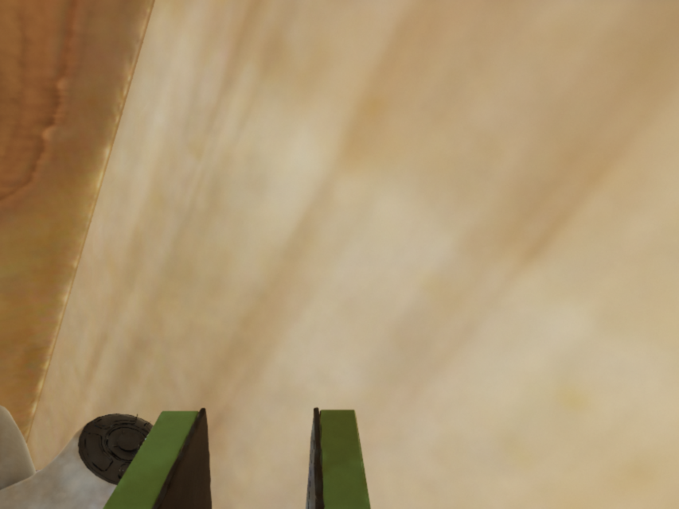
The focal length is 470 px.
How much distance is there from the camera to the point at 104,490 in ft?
1.02

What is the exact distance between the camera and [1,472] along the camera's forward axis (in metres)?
0.32

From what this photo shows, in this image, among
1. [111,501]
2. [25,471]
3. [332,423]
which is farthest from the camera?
[25,471]

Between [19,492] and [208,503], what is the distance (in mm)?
297

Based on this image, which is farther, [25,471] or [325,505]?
[25,471]

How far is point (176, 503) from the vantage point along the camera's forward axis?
7.3 cm

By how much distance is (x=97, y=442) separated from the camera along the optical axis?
0.33 meters

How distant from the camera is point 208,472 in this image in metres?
0.09

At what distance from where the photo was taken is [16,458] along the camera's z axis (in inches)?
13.36

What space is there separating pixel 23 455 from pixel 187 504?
0.36 meters

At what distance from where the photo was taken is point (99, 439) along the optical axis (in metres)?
0.33

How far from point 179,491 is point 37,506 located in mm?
307

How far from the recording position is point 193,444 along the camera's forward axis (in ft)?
0.28

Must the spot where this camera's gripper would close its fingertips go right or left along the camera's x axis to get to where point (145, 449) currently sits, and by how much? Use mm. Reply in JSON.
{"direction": "left", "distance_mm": 17}

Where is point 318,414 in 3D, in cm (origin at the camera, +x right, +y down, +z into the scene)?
(-0.4, 3.2, 9.3)

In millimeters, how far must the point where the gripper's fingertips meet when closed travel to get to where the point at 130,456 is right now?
293

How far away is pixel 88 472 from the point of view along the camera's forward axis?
1.021 feet

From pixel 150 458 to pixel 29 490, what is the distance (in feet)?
1.02

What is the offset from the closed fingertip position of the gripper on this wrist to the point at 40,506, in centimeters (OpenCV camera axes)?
(-17.8, 12.1, 20.1)

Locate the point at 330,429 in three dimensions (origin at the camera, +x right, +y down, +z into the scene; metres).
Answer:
(-0.002, 0.033, 0.088)

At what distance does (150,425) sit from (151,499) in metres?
0.35

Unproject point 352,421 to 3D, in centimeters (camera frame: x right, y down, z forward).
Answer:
(0.2, 3.2, 9.1)

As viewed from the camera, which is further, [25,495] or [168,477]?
[25,495]

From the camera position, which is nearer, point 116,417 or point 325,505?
point 325,505

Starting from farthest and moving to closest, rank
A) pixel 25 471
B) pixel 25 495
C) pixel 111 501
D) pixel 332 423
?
pixel 25 471
pixel 25 495
pixel 332 423
pixel 111 501

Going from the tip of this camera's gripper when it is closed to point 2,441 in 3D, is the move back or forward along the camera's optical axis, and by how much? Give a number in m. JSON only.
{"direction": "forward", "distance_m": 0.245}
